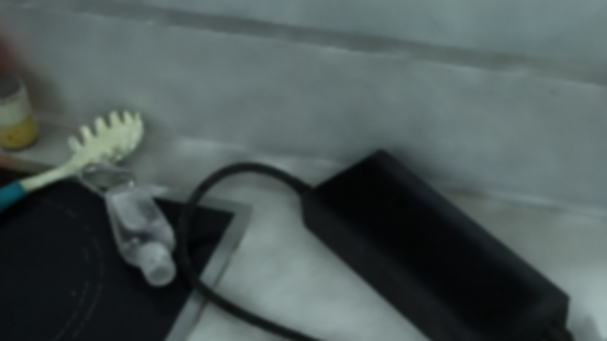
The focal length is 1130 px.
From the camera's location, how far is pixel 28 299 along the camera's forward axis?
2.264ft

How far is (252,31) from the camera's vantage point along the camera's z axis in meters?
0.716

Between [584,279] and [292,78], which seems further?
[292,78]

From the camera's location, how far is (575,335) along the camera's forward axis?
640 mm

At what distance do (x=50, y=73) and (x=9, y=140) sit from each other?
5.5 centimetres

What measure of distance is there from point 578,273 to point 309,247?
6.49 inches

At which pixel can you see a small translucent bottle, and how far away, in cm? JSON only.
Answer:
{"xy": [136, 241], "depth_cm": 68.6}

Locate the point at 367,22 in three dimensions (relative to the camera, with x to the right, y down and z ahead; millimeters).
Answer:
(39, -91, 695)

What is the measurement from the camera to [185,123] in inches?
30.90

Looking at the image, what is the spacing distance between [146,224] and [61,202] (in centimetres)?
8.8

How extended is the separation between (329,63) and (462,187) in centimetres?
12.1

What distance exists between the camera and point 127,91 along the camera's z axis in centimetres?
78.3

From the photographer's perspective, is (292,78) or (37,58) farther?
(37,58)

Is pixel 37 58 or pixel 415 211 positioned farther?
pixel 37 58

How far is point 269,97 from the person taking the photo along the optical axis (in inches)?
29.18

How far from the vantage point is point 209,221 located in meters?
0.727

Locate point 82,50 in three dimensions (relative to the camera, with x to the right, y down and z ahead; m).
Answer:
(-0.151, -0.082, 0.771)

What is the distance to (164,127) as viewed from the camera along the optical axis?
795mm
